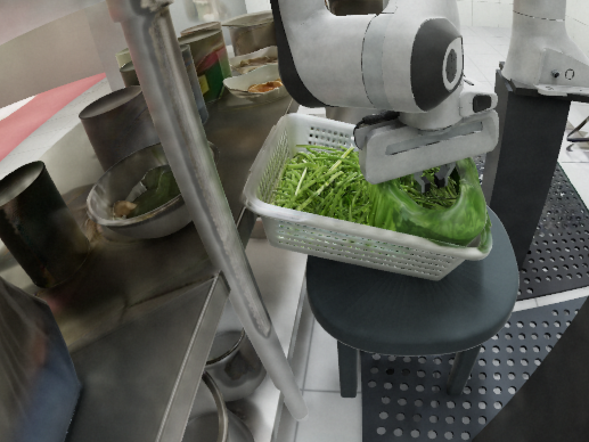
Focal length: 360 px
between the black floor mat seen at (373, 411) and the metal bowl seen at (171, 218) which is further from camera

The black floor mat.

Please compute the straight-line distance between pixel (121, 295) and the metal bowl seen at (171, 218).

102 mm.

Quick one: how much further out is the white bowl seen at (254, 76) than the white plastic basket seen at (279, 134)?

196 mm.

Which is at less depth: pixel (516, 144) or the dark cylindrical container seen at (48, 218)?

The dark cylindrical container seen at (48, 218).

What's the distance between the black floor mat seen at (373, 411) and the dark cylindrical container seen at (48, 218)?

689 mm.

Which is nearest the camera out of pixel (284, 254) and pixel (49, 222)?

Pixel (49, 222).

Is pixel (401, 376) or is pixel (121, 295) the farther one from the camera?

Pixel (401, 376).

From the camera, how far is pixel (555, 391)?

283 mm.

